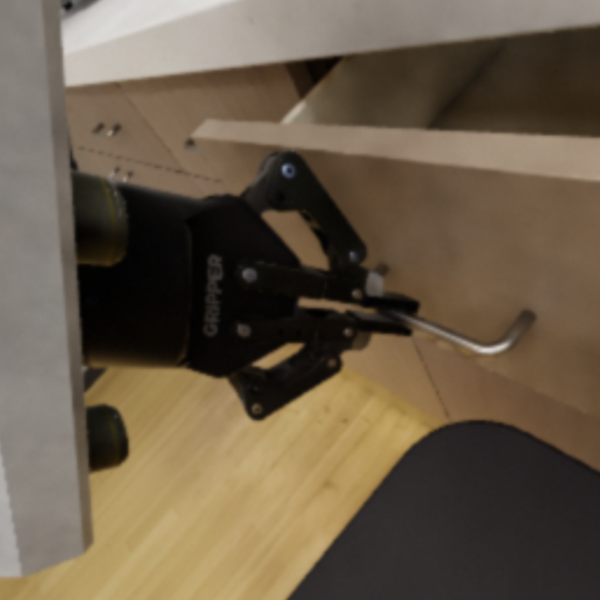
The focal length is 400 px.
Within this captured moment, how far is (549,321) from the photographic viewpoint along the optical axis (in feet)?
0.592

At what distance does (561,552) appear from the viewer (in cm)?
5.8

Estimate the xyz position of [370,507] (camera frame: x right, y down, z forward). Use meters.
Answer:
(0.017, 0.050, 0.082)

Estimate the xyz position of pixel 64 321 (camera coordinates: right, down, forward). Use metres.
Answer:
(-0.049, 0.008, 0.093)

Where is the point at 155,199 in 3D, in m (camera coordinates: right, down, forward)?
(-0.052, -0.031, 0.173)

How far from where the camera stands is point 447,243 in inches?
7.96

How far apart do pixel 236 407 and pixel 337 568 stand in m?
1.298

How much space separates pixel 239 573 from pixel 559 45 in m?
1.133

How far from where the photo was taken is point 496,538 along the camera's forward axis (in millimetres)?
65

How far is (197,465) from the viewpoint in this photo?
1227 millimetres

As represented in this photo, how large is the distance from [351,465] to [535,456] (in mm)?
979

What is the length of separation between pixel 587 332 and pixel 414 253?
0.098m

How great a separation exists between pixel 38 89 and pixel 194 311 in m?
0.110

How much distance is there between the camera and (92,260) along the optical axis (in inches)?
4.22

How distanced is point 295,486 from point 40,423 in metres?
1.028

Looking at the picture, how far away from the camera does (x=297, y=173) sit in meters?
0.188

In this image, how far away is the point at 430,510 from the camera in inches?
2.95

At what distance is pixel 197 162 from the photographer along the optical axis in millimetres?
725
